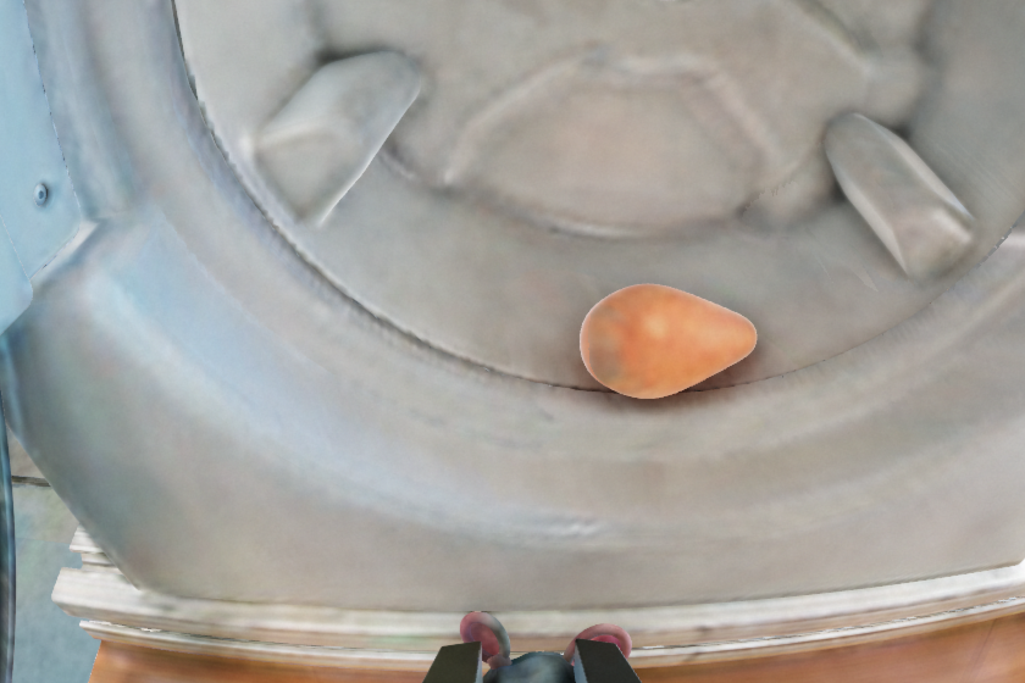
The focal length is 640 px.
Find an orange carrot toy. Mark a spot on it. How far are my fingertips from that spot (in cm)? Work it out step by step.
Where the fingertips would meet: pixel (528, 678), depth ≈ 17.2 cm
Orange carrot toy: pixel (638, 326), depth ≈ 15.9 cm
Forward = object depth - fingertip depth = 15.9 - 17.2 = -1.3 cm
Right of the fingertips ≈ 2.8 cm
Down from the fingertips ≈ -9.8 cm
Distance = sqrt(forward^2 + right^2 + down^2) = sqrt((-1.3)^2 + 2.8^2 + (-9.8)^2) = 10.3 cm
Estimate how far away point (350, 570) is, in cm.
18.0
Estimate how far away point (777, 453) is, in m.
0.179
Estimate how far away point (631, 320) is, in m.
0.160
